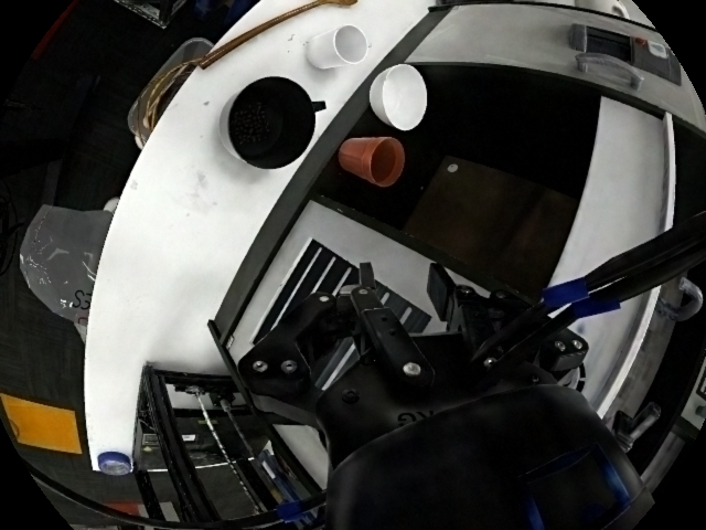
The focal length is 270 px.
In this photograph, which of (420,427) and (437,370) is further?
(437,370)

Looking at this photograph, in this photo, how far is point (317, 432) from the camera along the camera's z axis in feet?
0.87

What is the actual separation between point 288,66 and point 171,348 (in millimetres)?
549

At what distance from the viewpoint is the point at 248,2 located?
0.53 meters

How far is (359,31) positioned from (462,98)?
0.688ft

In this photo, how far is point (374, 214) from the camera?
1.703 ft

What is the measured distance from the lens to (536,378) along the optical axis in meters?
0.07

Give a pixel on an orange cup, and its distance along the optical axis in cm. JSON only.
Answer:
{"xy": [377, 160], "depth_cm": 41.3}

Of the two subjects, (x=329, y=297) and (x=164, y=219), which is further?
(x=164, y=219)

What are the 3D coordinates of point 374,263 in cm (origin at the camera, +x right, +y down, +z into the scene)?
(2.4, -0.2, 29.5)

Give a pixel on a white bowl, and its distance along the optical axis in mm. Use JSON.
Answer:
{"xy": [409, 97], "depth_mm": 410}

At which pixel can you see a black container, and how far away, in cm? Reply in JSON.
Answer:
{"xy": [285, 137], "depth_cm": 38.5}

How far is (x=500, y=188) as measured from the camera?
493mm

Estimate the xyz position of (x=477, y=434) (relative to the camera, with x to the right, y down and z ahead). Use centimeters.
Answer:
(1.9, 2.6, 3.2)

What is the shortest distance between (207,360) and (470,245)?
60.0cm

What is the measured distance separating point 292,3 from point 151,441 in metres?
0.87

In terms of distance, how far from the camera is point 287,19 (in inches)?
11.11

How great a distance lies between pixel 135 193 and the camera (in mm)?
278

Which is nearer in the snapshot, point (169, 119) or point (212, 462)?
point (169, 119)

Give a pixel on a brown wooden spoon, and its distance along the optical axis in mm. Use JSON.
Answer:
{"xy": [263, 27], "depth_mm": 266}

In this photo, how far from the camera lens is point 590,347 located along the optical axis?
0.475ft
